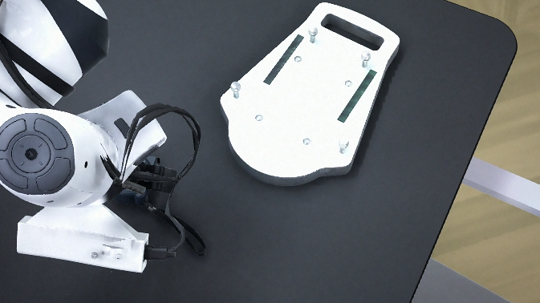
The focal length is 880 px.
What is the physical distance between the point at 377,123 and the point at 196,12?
30.5cm

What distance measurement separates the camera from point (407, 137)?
44.63 inches

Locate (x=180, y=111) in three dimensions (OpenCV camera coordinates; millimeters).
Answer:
(-89, -40, 874)

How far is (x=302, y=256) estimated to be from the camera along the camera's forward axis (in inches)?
41.40

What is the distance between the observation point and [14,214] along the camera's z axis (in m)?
1.079

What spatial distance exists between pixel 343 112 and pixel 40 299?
1.427 ft

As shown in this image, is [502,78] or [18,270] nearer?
[18,270]

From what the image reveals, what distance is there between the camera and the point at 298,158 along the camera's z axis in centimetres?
109.2

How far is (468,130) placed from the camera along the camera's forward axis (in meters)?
1.139

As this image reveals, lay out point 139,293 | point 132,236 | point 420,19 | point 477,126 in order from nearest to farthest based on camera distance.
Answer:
1. point 132,236
2. point 139,293
3. point 477,126
4. point 420,19

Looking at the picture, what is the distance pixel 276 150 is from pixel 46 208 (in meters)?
0.313

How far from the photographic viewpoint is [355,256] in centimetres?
105.1

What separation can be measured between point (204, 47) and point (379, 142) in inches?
10.81

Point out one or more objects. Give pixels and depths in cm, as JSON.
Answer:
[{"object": "thick white plate", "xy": [274, 104], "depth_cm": 113.2}]

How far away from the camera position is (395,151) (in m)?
1.124

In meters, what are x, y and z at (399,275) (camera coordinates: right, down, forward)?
(0.153, 0.146, 1.040)

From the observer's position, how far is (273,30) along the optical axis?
1220 mm

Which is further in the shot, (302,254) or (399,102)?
(399,102)
